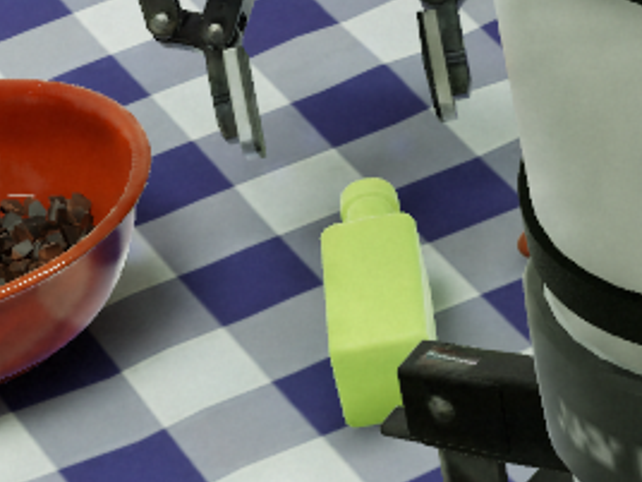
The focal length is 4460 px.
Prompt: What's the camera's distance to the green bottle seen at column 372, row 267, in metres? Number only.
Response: 1.52

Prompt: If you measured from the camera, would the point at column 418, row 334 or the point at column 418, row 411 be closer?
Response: point at column 418, row 411

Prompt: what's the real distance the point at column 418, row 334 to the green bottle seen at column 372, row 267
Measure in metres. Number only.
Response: 0.05

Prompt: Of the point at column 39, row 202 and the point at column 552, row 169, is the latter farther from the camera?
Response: no

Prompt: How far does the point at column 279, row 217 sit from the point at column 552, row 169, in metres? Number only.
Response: 0.75

